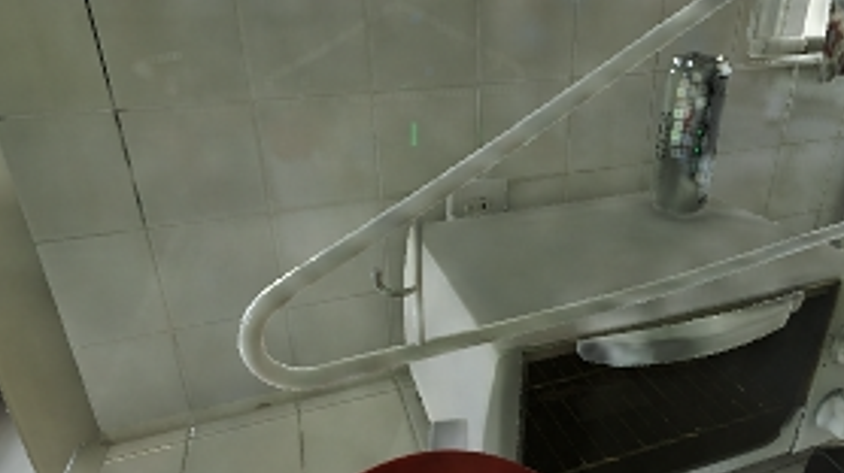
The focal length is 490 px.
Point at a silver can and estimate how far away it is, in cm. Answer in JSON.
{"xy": [702, 77], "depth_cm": 46.2}
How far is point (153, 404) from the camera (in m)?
0.515
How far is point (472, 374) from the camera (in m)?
0.342
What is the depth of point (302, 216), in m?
0.499
